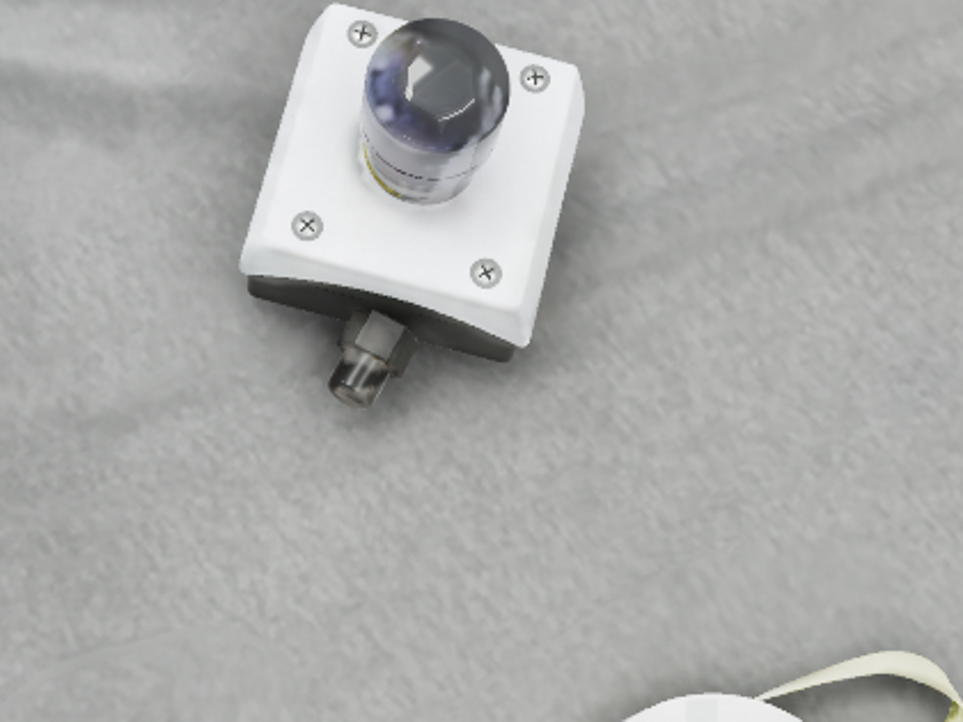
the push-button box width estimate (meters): 0.078
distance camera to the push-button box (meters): 0.505
